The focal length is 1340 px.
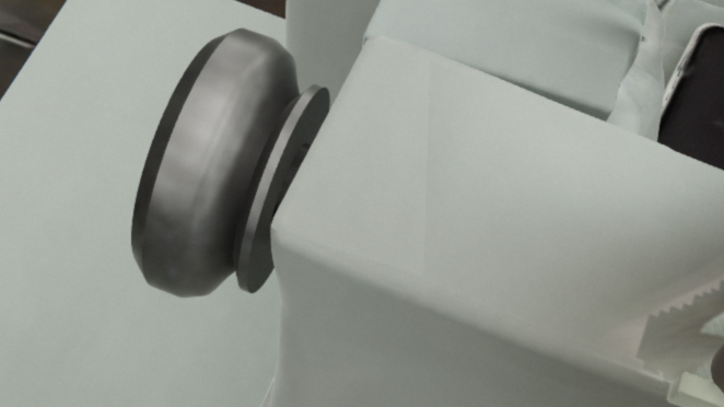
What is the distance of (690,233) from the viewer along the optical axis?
37.3cm

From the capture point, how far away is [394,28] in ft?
1.375

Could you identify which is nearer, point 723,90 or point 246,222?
point 246,222

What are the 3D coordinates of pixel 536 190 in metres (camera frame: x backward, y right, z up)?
(-0.376, 0.048, 0.003)

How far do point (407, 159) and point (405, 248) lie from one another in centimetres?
2.9

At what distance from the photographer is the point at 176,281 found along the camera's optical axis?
0.397 metres

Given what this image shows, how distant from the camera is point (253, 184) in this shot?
0.386 metres

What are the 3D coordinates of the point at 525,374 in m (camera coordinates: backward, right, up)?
(-0.369, 0.045, -0.047)

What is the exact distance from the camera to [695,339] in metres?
0.356

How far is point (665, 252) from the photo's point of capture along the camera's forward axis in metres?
0.369

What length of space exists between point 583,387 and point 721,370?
0.175ft

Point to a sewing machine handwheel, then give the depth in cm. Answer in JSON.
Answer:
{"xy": [207, 182], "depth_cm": 37.7}

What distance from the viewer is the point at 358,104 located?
1.266ft

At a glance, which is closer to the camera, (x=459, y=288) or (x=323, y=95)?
(x=459, y=288)

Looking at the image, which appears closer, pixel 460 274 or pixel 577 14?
pixel 460 274

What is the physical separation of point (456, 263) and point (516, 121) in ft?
0.164

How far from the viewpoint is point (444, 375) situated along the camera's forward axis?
0.392 m

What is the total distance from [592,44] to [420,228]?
101mm
